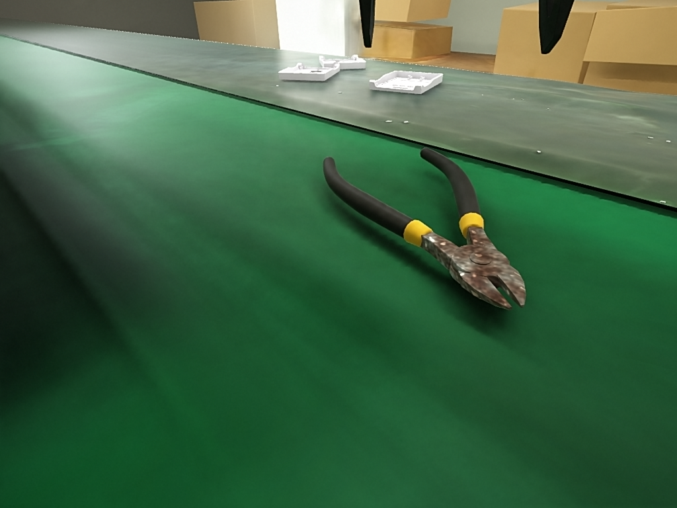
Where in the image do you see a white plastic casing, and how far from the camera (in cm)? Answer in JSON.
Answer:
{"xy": [294, 73], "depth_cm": 53.0}

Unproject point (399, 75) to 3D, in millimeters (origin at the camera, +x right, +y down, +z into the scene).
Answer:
(84, -247, 530)

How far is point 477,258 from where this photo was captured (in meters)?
0.150

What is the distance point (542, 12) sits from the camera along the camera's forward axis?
0.188 m

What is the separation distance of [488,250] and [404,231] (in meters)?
0.037

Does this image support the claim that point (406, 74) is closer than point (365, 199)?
No

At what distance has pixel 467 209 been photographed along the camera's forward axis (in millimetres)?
183

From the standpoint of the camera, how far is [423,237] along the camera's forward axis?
0.545 ft

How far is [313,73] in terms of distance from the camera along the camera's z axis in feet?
1.718

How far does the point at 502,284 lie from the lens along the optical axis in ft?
0.465

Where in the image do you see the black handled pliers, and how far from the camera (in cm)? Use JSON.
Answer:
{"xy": [486, 266], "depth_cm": 14.6}

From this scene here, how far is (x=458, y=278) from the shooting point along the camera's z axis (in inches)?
5.79

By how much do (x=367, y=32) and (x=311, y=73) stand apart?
0.377 m

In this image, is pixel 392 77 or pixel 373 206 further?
pixel 392 77

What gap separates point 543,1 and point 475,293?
157 mm

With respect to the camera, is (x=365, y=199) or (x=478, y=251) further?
(x=365, y=199)

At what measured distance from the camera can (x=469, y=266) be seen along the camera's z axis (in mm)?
146

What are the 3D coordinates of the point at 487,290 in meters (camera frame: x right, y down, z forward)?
(0.053, 0.013, 0.136)
